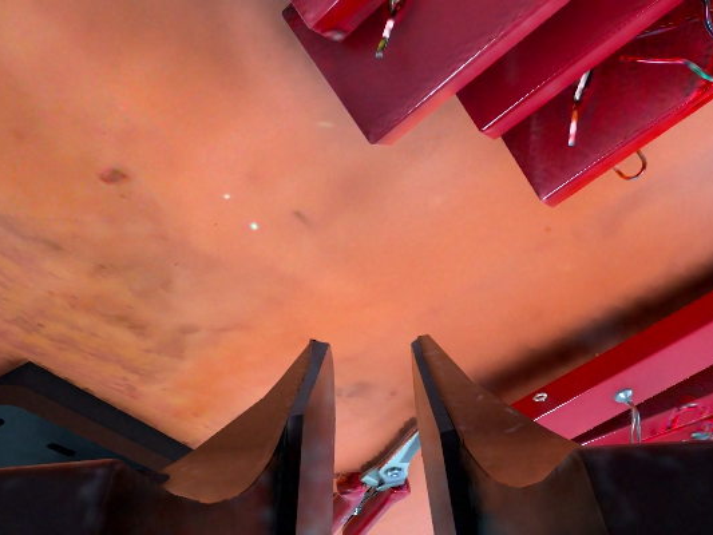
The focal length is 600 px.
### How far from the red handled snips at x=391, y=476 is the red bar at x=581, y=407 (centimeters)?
My estimate is 13.8 cm.

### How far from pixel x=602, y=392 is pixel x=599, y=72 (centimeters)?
My estimate is 18.4 cm.

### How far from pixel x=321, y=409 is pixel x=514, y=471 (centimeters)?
My estimate is 5.8 cm.

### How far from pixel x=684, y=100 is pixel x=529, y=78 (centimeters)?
My estimate is 4.7 cm.

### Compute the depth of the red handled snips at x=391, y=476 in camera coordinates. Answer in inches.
It's roughly 15.4 in from the lens.

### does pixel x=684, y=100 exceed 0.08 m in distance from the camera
yes

